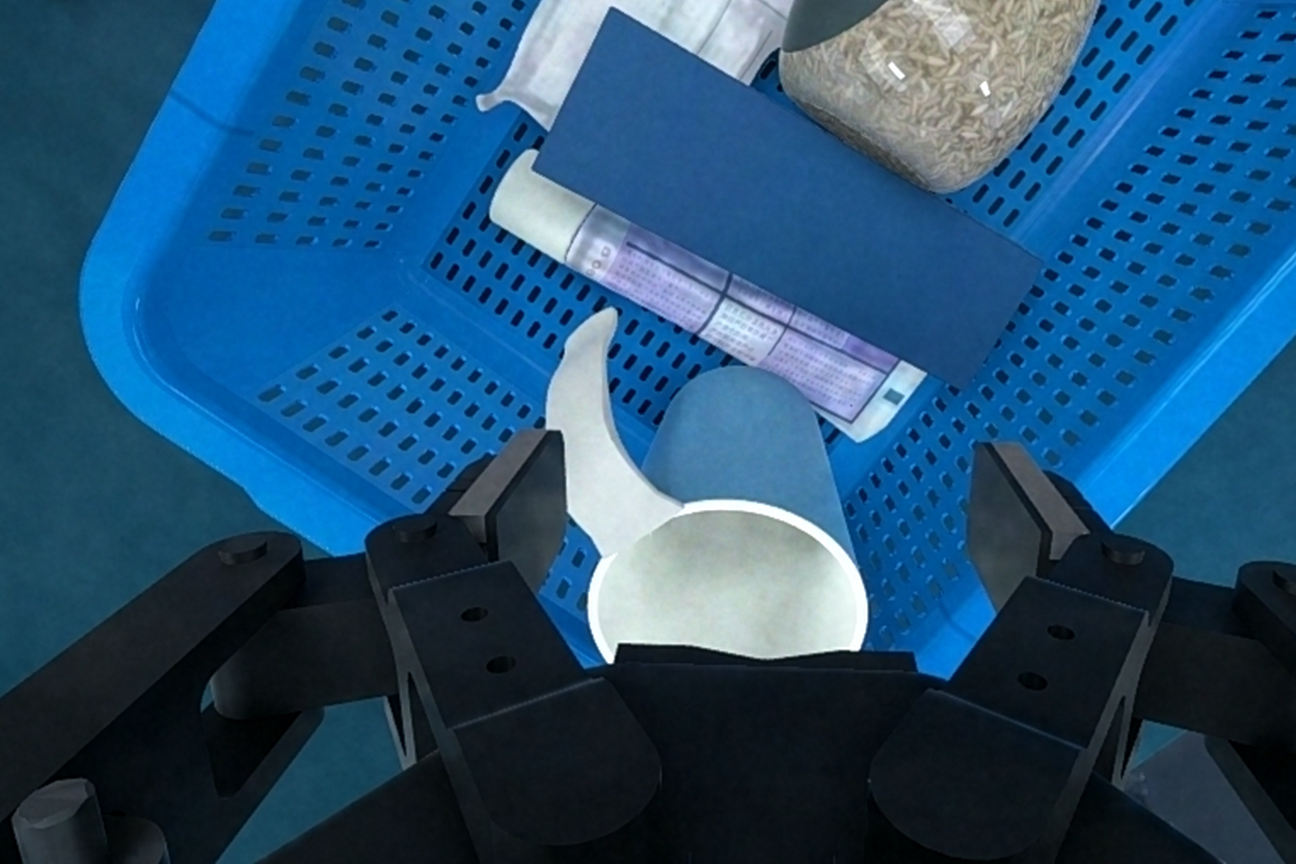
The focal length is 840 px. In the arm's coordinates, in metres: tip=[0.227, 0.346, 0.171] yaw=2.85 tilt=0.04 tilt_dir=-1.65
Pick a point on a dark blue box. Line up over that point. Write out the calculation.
Dark blue box: pixel (701, 142)
Spot straight below the gripper: (773, 319)
Gap right in the picture ~ -0.024 m
Gap up in the picture ~ 0.061 m
Picture right, in the arm's axes = (cos(yaw), sin(yaw)) = (cos(2.85), sin(2.85)) = (-0.958, 0.287)
Picture up, in the arm's axes = (-sin(yaw), cos(yaw)) = (-0.287, -0.958)
Move = gap right * picture right + gap up * picture up = -0.024 * (-0.958, 0.287) + 0.061 * (-0.287, -0.958) = (0.005, -0.065) m
New position = tip + move = (0.227, 0.346) + (0.005, -0.065) = (0.232, 0.281) m
Length of the move = sqrt(0.005**2 + (-0.065)**2) = 0.065 m
Lined up before moving (within 0.02 m)? 0.065 >= 0.02, so no
